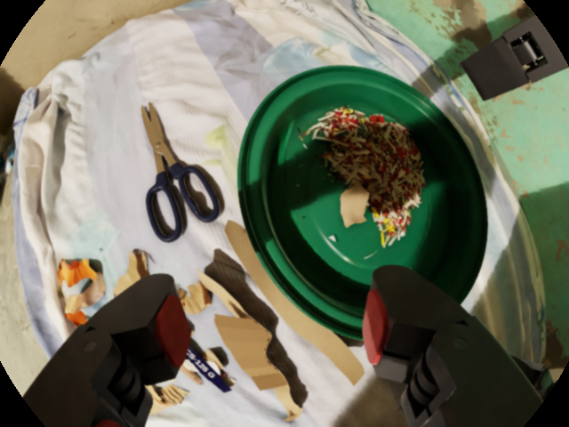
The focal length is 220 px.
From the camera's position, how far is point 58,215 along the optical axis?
23.0cm

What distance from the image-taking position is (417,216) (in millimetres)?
278

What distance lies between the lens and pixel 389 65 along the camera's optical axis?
346 mm

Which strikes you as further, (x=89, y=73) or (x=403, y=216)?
(x=89, y=73)

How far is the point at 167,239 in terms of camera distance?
0.766ft

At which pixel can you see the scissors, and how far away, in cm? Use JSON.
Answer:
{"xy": [152, 130], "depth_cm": 27.1}

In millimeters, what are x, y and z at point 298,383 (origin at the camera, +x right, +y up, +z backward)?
(17, -216, -222)

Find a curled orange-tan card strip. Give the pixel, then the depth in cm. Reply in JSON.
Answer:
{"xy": [68, 276], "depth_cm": 19.7}

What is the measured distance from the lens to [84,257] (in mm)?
227

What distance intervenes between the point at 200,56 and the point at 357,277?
17.76 inches

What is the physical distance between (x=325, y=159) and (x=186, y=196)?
0.182 metres

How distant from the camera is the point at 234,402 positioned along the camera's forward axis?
20.3 centimetres

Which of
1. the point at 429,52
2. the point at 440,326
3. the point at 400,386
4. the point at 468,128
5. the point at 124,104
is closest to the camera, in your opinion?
the point at 440,326

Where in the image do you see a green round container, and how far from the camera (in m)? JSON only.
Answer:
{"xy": [280, 165], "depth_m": 0.278}

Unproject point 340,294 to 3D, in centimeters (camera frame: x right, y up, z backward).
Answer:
(6.7, -9.8, -24.8)

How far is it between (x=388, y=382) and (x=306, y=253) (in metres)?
0.231

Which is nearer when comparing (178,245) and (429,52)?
(178,245)

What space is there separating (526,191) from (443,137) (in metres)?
0.361

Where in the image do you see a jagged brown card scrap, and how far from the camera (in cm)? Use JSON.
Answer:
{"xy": [244, 341], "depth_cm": 20.2}

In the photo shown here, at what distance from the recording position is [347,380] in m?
0.225

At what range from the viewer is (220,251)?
0.822ft

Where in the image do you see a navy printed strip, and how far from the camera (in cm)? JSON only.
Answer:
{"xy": [205, 373], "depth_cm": 20.9}
